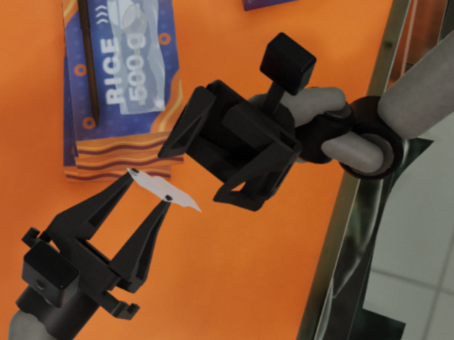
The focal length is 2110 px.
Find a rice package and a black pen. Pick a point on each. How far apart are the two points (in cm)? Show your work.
Rice package: pixel (98, 143), depth ≈ 201.8 cm
Black pen: pixel (85, 44), depth ≈ 202.8 cm
Offset across the image ≈ 9.6 cm
Depth offset = 202.8 - 201.8 = 1.0 cm
Straight-line distance = √(offset across the image² + depth offset²) = √(9.6² + 1.0²) = 9.7 cm
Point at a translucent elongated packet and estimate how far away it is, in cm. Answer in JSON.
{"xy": [147, 182], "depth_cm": 170.8}
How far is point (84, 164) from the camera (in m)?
2.080
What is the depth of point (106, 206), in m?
1.743
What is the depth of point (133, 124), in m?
2.010
